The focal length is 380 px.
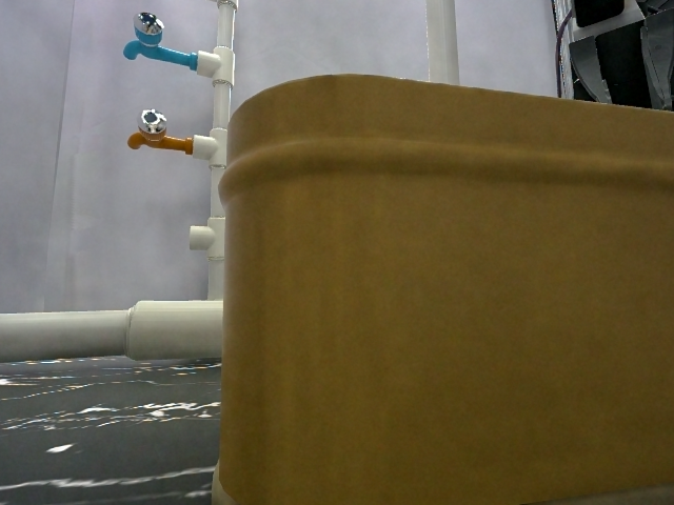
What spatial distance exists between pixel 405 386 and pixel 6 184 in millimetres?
713

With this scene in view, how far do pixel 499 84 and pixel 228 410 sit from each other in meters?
1.003

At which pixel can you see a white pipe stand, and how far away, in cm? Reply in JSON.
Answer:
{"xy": [84, 329], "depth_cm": 20.7}

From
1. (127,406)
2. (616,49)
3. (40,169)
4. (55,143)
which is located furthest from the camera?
(55,143)

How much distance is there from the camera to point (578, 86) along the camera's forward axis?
0.363 meters

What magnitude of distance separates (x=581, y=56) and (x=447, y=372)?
42.8cm

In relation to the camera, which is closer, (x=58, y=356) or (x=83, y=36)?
(x=58, y=356)

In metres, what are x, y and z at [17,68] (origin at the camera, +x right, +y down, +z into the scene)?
(-0.472, -0.272, 0.584)

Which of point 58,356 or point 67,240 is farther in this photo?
point 67,240

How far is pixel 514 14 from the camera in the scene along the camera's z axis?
91.7 centimetres

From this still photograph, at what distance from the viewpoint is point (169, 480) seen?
0.065m

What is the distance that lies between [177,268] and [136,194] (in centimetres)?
15.6

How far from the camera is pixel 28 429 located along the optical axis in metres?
0.099

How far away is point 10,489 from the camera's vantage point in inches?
2.54

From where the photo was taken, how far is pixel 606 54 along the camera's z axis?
35.1 cm

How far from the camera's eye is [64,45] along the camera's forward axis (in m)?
0.715

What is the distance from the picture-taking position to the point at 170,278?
2.182ft

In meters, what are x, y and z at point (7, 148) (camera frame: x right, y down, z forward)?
(-0.469, -0.148, 0.565)
